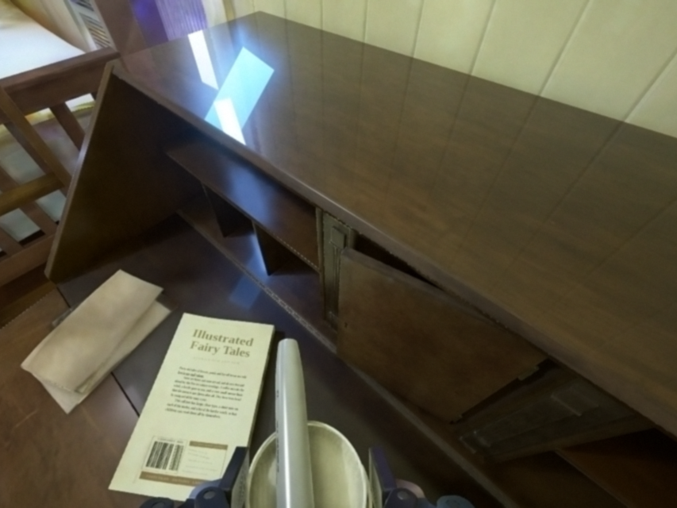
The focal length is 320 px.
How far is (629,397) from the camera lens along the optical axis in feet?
0.56

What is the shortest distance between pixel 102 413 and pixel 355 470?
38.1cm

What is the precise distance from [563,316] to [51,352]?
0.57m

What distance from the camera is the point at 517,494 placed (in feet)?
1.13

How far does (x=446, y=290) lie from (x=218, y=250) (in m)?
0.42

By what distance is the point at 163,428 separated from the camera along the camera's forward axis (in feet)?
1.13

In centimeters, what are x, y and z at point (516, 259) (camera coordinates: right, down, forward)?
(11.5, 0.3, 21.6)

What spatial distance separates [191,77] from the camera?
14.79 inches

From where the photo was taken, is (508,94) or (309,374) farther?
(309,374)

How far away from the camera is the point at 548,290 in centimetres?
20.2

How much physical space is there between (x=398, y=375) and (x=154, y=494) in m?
0.28

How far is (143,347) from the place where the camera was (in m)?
0.43

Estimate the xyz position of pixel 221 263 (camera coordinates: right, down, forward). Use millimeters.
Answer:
(-196, 15, 519)

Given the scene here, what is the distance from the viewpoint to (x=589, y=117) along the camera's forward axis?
0.33 metres

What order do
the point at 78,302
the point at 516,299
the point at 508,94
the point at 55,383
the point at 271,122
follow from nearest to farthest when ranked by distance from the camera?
the point at 516,299, the point at 271,122, the point at 508,94, the point at 55,383, the point at 78,302

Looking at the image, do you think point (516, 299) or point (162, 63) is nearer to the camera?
point (516, 299)

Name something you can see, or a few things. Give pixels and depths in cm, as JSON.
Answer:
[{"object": "beige paper", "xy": [74, 361], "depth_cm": 40.2}, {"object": "wooden cabinet door", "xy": [378, 336], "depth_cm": 31.6}, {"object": "marker pen", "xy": [286, 402], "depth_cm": 16.2}]

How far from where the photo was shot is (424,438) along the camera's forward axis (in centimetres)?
37.5
